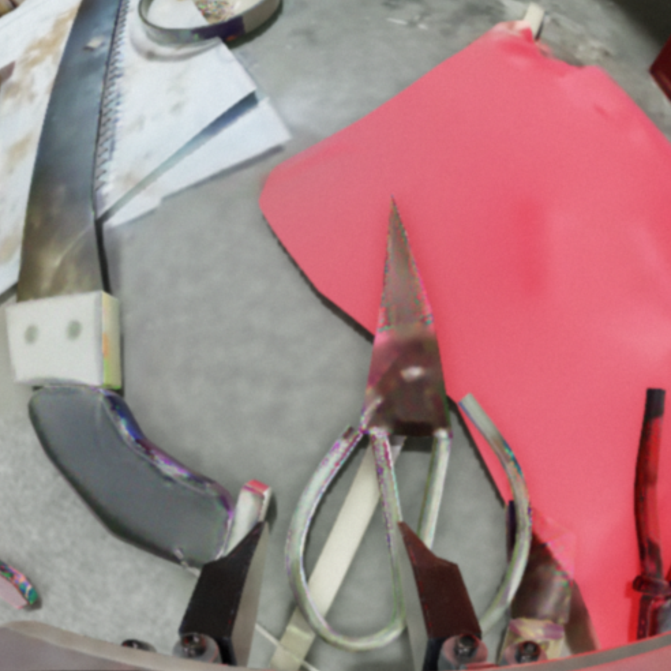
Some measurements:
How far from the camera would you say point (280, 225) is? (in centimeters) Roughly is fine. Number only.
Answer: 23
From where this photo was taken, how far away is the hand saw located at (107, 475)? (in centimeters) Roughly is fine. Number only.
Answer: 19
How far into the scene is point (314, 240), counting from the camera? (in centimeters) Roughly is fine. Number only.
Answer: 22
Is the shears located at (407, 375) more than 10 cm from where the picture was taken? Yes or no?
Answer: Yes
